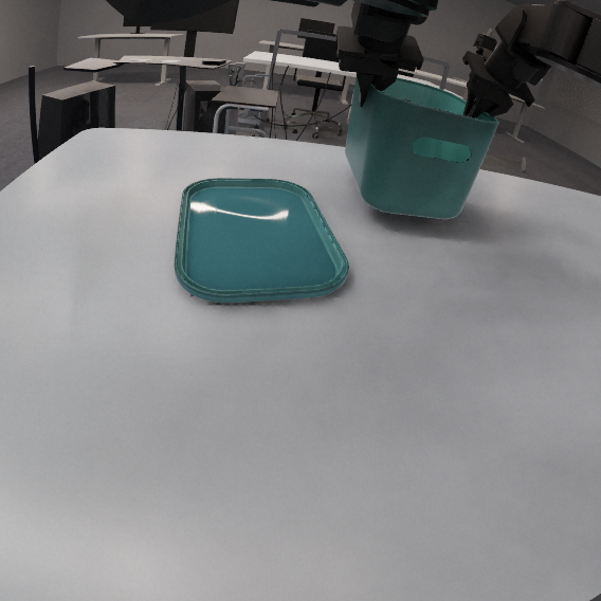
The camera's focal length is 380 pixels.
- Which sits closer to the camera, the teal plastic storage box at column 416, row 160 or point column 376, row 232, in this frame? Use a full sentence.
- Between point column 376, row 232 and the teal plastic storage box at column 416, row 160, the nearer to the camera turns out to be the teal plastic storage box at column 416, row 160.
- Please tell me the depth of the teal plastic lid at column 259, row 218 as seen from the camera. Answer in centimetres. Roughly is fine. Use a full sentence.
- The photo places the teal plastic lid at column 259, row 218 at a depth of 45 centimeters.
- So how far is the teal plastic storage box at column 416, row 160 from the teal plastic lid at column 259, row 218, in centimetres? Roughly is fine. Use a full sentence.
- The vector from the teal plastic storage box at column 416, row 160 to the teal plastic lid at column 259, row 218 has a length of 20 centimeters.
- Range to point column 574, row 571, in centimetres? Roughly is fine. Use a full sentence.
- Relative to the camera, point column 574, row 571 sits at a depth of 15 centimeters.
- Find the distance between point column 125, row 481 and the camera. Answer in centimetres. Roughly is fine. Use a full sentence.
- Relative to the camera, point column 125, row 481 sits at a depth of 20 centimeters.
